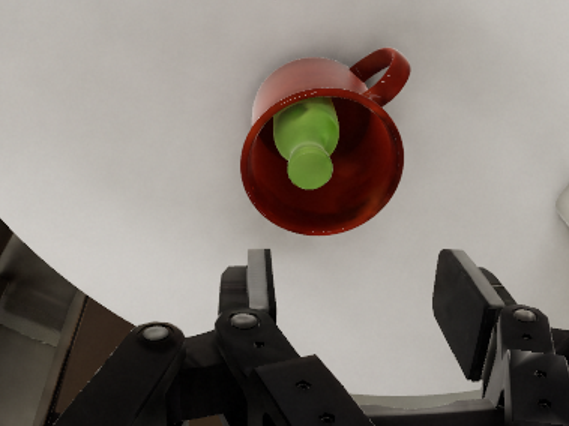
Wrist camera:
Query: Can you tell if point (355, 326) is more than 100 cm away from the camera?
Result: No
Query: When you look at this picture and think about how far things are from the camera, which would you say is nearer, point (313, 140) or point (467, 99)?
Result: Point (313, 140)
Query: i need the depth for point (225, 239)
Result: 44.4 cm
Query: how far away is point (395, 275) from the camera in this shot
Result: 47.5 cm
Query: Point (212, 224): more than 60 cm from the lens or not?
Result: No
